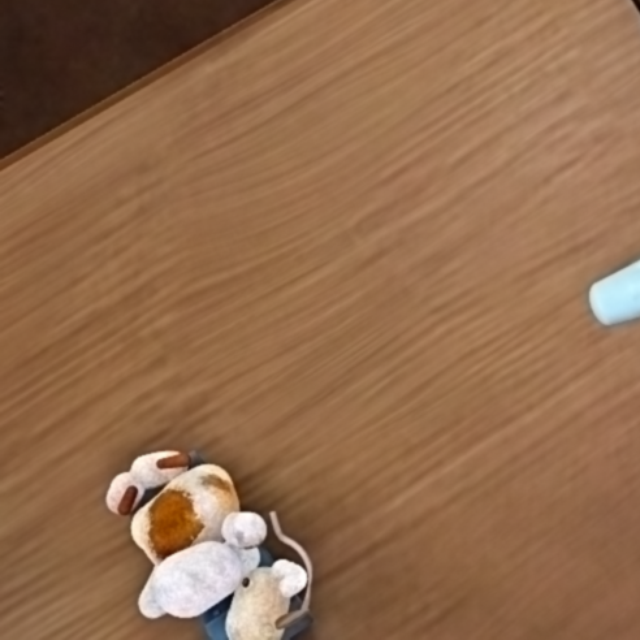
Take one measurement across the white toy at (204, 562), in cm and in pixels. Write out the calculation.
Real size ≈ 4.9 cm
Edge pixels: (190, 617), (228, 474)
Size in pixels = √((228 - 190)² + (617 - 474)²) = 148 px
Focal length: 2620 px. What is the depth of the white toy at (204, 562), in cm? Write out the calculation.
Distance = focal length · real size / size in pixels = 2620 · 4.9 / 148 = 86.7 cm
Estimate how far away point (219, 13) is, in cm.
172.3
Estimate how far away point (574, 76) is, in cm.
93.1
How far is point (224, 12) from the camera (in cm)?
172.3
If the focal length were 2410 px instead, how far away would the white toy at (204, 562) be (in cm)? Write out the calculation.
Distance = focal length · real size / size in pixels = 2410 · 4.9 / 148 = 79.8 cm
